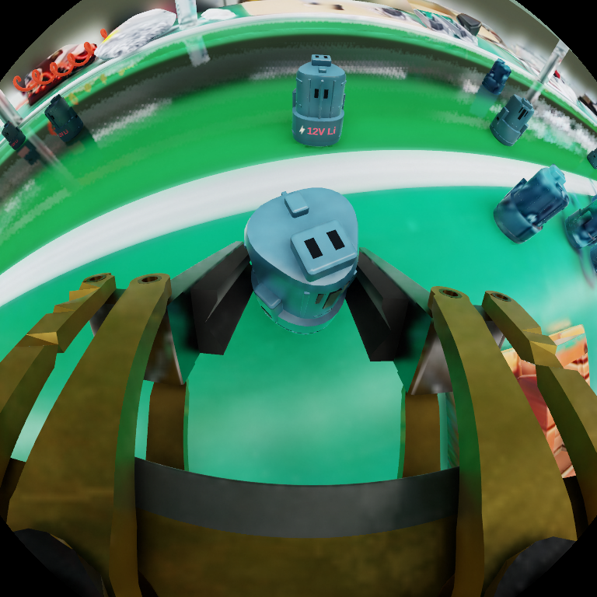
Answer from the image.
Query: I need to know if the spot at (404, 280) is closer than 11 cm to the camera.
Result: Yes.
